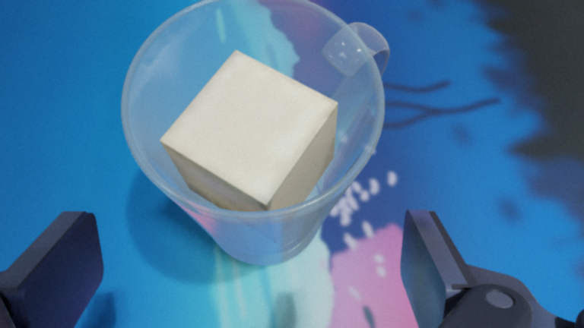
Up or down, and how much, to bring the fingers in line with the beige cube block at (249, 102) in the wrist camera picture? Use a full sentence.
Answer:
In tool coordinates, the vertical delta from the gripper's pointing axis to the beige cube block is 22 millimeters up.
my fingertips and the point at (439, 212): how far apart? Tell me briefly.
Answer:
Distance from the fingertips to the point at (439, 212): 172 millimeters.
What is the projected distance from the fingertips to the beige cube block along the approach direction? Use a full sentence.
Answer:
For the fingertips to be even with the beige cube block, the arm must advance 56 millimeters.
Measure the sideways offset of the beige cube block from the jaws. Use a full sentence.
Answer:
The TCP must translate sideways to align with the beige cube block, by 6 millimeters left.
Which way is the point at (472, 90) from the fingertips, left or right, and how far? Use a full sentence.
Answer:
For the fingers to line up with the point at (472, 90), the hand should shift 131 millimeters right.
